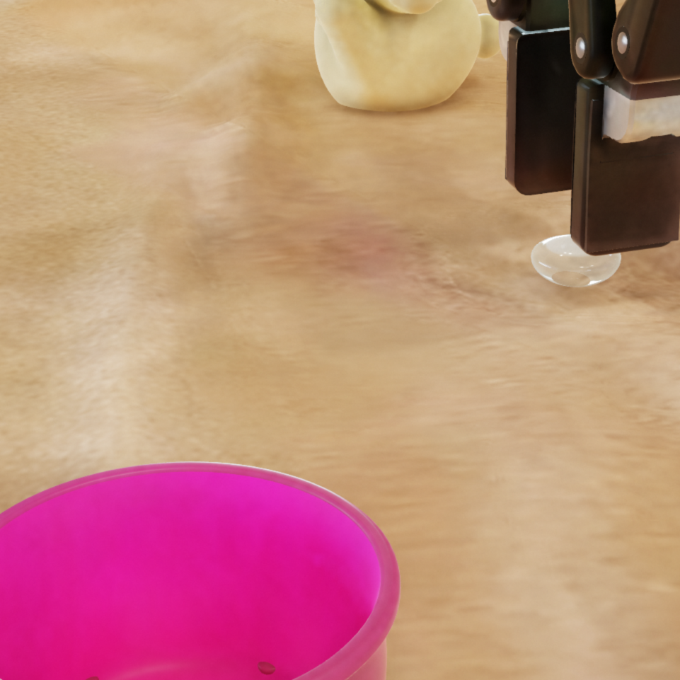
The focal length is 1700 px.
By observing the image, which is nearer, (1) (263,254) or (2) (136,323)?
(2) (136,323)

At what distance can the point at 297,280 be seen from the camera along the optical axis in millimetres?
388

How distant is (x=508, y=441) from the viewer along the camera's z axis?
31.6 cm

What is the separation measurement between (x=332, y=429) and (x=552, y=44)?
10.5 cm

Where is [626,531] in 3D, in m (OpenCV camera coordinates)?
(0.049, 0.033, 0.291)

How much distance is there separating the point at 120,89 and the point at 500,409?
0.776 ft

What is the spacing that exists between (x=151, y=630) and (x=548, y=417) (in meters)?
0.103

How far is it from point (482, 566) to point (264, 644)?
0.050 meters

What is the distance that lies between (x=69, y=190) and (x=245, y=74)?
0.081m

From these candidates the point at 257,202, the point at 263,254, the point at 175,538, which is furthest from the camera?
the point at 257,202

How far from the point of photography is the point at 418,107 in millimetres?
483

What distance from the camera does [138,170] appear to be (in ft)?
1.506

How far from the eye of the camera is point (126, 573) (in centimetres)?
24.8

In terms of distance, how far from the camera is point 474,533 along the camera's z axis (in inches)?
11.48

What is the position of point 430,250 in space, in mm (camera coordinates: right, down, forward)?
(21, -21, 396)

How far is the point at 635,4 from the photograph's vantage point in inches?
12.09

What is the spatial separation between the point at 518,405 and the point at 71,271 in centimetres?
12.3

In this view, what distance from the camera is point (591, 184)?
1.135ft

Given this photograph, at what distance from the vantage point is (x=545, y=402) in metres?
0.330

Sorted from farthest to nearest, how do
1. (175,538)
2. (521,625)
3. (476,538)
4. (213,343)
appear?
(213,343)
(476,538)
(521,625)
(175,538)

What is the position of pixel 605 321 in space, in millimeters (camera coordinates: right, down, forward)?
(56, -4, 361)

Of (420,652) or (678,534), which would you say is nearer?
(420,652)
